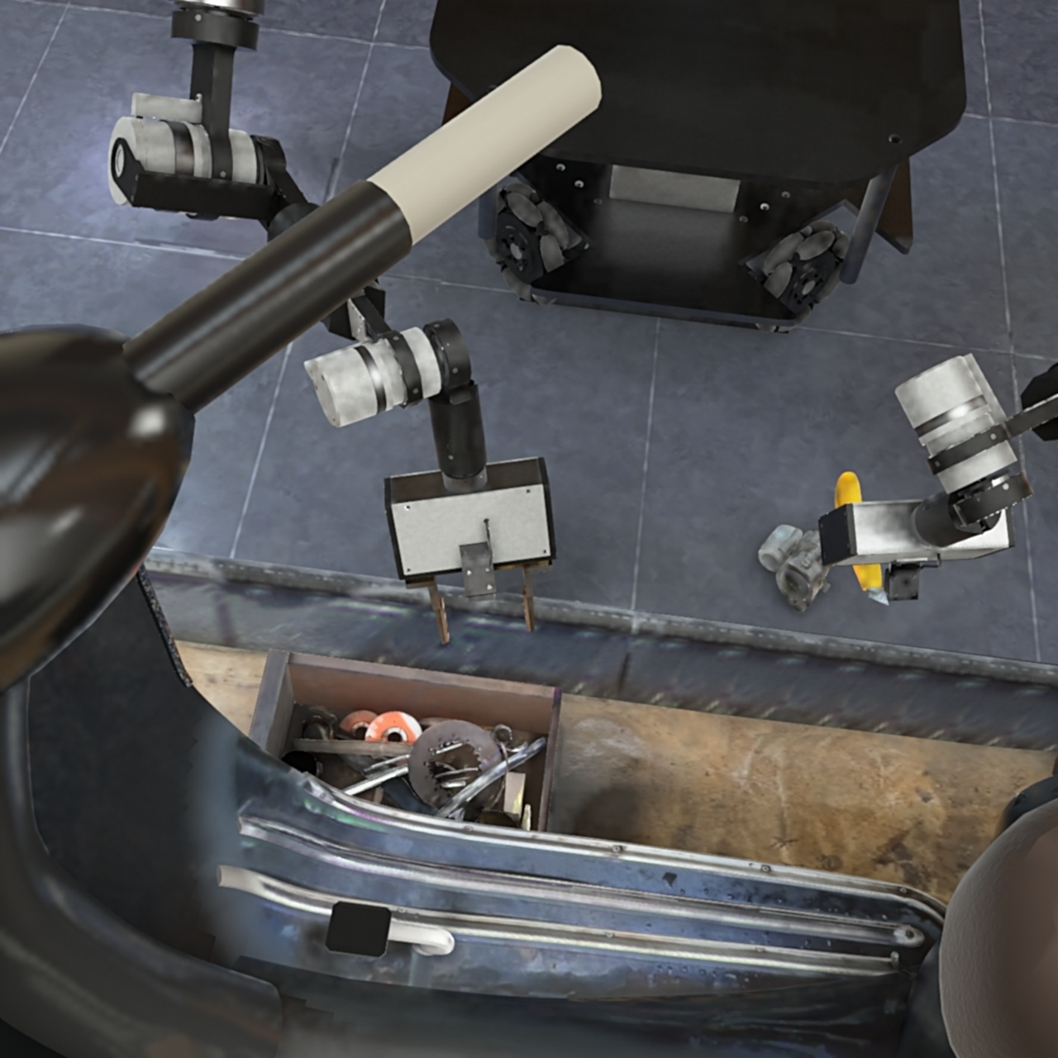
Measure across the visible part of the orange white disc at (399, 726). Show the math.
True size ~ 5.4 cm
Edge pixels: (369, 724), (421, 729)
Apparent size = sqrt((421 - 369)**2 + (729 - 724)**2) = 52 px
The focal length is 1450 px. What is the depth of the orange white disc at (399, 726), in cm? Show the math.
Distance from the camera = focal length * true size / apparent size = 1450 * 5.4 / 52 = 150.6 cm
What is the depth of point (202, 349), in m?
0.522
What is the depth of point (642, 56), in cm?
139.9
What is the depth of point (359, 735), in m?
1.522
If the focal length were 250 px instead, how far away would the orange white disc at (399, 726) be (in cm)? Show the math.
Distance from the camera = focal length * true size / apparent size = 250 * 5.4 / 52 = 26.0 cm
